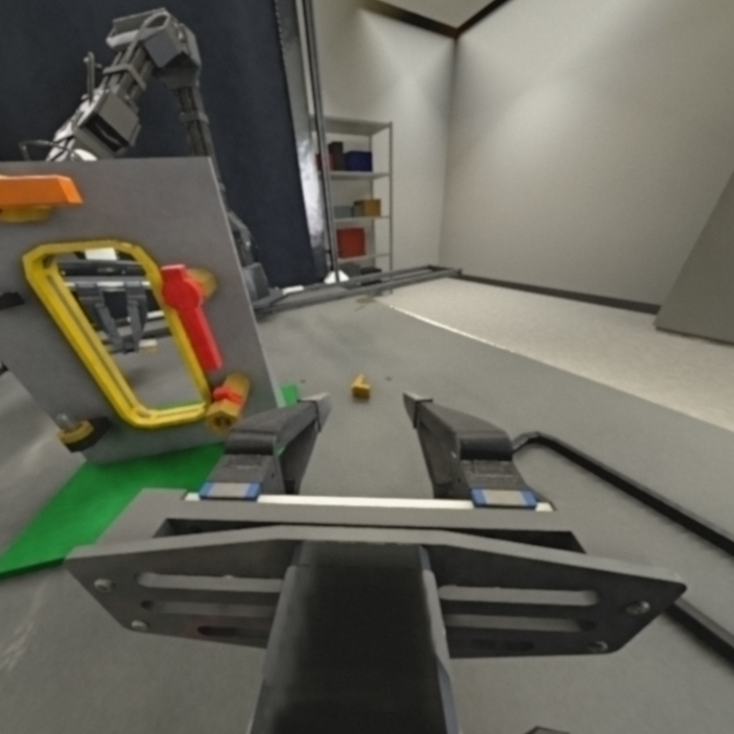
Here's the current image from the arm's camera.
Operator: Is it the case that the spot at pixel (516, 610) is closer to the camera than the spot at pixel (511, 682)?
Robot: Yes.
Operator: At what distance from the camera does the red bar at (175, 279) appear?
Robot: Roughly 14.8 centimetres.
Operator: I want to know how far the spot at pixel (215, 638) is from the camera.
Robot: Roughly 8.0 centimetres.
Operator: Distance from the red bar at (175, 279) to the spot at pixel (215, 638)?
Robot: Roughly 16.6 centimetres.
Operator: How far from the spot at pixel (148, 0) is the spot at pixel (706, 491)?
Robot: Roughly 109.6 centimetres.
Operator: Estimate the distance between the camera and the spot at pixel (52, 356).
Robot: Roughly 18.4 centimetres.
